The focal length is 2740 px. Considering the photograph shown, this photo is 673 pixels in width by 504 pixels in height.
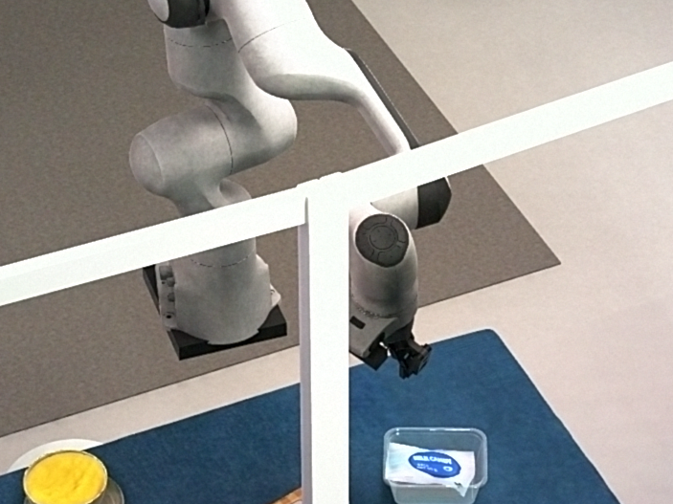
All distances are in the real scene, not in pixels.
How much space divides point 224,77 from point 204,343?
47.6cm

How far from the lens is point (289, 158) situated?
18.548 ft

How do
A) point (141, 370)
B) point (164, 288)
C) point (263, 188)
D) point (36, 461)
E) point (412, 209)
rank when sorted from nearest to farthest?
point (412, 209), point (36, 461), point (164, 288), point (141, 370), point (263, 188)

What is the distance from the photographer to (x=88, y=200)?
18.223 ft

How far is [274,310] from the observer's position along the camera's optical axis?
4176 mm

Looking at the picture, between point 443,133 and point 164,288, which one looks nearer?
point 164,288

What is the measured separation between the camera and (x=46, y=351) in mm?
5208

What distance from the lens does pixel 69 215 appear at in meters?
5.518

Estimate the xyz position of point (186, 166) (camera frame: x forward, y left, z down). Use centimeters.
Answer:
(389.4, 21.3, -12.1)

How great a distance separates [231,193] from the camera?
4017 mm

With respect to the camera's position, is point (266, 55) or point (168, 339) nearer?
point (266, 55)

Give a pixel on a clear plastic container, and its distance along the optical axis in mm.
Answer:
(458,438), 3934 mm

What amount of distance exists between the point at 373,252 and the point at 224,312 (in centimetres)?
66.4

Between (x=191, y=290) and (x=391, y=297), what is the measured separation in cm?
62.6

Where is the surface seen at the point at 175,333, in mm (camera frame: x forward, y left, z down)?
(4138, 242, 123)

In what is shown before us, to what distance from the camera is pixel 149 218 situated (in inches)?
216.87

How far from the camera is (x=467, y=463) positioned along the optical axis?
3917mm

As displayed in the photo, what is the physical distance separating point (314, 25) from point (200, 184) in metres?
0.409
